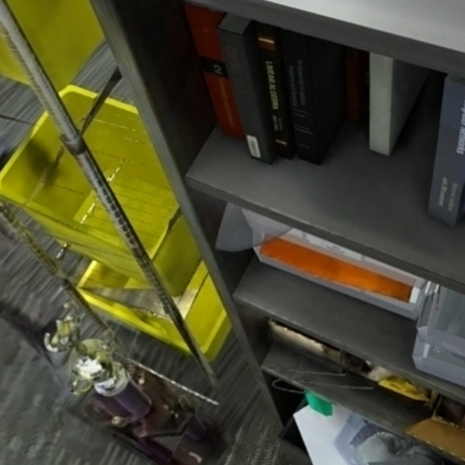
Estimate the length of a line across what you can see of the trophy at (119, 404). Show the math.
True span ≈ 17.3 cm
Opposite edges: (104, 425), (147, 370)
Span in the image = √((147 − 104)² + (425 − 370)²) = 70 px
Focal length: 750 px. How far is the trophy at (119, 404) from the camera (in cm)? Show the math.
Depth = focal length × true span / span in the image = 750 × 17.3 / 70 = 185.4 cm
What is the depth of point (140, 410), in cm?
185.1
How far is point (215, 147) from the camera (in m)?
0.941
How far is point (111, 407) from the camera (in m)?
1.941
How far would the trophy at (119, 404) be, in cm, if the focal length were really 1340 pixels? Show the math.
Depth = focal length × true span / span in the image = 1340 × 17.3 / 70 = 331.2 cm
